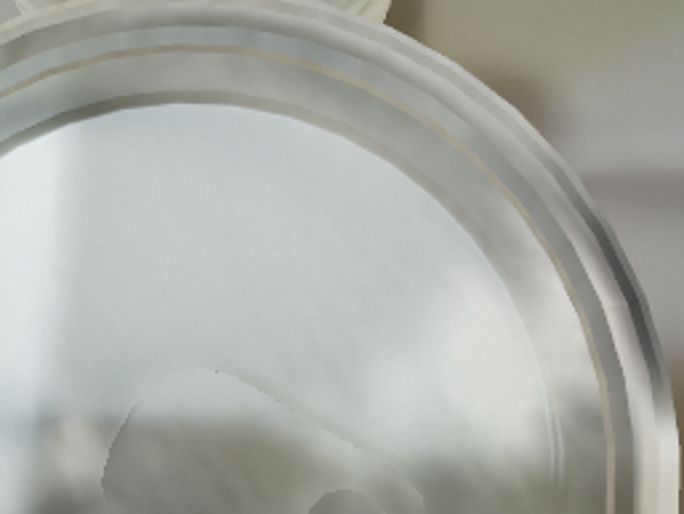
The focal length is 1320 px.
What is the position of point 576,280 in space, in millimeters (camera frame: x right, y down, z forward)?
(16, 2, 91)

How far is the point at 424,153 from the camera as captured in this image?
9.0cm

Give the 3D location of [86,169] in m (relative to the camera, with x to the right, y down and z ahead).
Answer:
(-0.018, -0.006, 0.089)

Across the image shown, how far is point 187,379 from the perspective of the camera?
8.8 centimetres

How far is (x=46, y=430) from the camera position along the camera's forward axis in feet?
0.289

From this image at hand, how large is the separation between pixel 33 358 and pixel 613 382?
0.039 metres

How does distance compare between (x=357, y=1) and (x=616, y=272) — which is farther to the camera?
(x=357, y=1)

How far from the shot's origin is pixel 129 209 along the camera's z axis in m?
0.089

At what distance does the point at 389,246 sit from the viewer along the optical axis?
90 mm

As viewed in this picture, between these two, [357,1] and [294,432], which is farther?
[357,1]

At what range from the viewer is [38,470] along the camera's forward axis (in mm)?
88

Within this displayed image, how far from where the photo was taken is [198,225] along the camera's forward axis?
90 millimetres

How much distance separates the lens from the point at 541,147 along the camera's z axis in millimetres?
89

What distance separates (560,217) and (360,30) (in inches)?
0.73

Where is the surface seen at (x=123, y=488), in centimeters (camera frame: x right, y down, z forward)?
(-1.4, 1.5, 8.7)

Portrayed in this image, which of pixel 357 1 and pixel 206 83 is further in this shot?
pixel 357 1

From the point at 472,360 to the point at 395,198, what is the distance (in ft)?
0.040

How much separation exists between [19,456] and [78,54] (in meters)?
0.028

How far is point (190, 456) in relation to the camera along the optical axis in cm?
8.7

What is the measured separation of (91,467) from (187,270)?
0.015 meters

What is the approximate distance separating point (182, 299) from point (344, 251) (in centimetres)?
1.2
